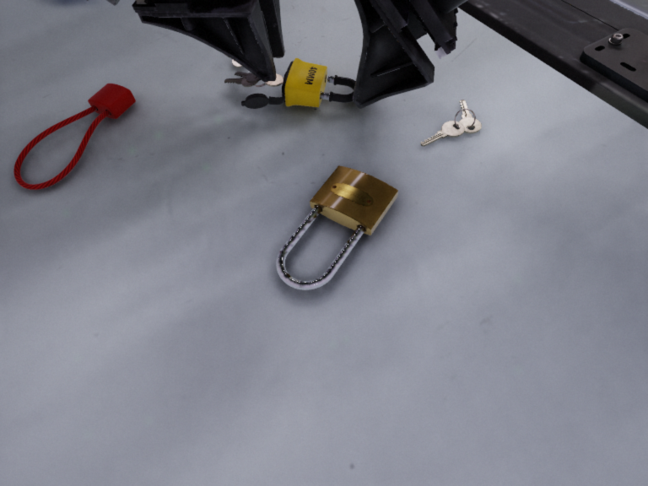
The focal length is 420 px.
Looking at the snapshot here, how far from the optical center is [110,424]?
0.27 m

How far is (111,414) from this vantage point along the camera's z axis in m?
0.28

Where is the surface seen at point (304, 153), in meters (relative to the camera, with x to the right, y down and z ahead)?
(-0.018, -0.082, 0.390)

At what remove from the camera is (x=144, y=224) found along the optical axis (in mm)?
359

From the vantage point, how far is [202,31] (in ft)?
1.21

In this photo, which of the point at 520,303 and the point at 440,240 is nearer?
the point at 520,303

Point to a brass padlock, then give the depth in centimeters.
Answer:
(339, 194), 33.8 centimeters

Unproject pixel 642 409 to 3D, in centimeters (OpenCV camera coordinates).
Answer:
(18.9, 9.9, 25.1)

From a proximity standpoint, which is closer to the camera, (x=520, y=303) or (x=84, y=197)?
(x=520, y=303)

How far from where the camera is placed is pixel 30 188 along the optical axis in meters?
0.39

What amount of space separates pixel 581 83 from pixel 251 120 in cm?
33.0

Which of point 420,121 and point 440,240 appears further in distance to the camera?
point 420,121

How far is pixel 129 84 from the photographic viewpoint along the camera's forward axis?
0.47m

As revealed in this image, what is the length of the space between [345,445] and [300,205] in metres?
0.19

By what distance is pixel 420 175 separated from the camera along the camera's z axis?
364mm

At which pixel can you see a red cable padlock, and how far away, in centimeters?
[110, 96], 43.0 centimeters

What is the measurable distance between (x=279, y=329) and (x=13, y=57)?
0.51m

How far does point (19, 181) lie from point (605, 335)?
0.49m

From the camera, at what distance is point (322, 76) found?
411mm

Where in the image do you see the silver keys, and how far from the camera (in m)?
[464, 126], 0.389 m
